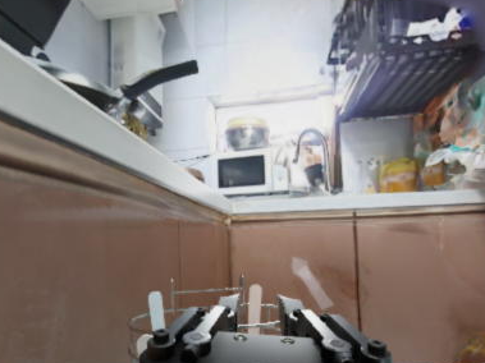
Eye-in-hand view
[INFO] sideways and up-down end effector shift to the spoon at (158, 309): left 3.8 inches, down 1.4 inches
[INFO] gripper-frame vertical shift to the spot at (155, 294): down 0.9 inches
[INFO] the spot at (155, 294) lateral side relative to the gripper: left
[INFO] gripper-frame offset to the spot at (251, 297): left 0.2 inches, down 1.1 inches, forward 3.6 inches
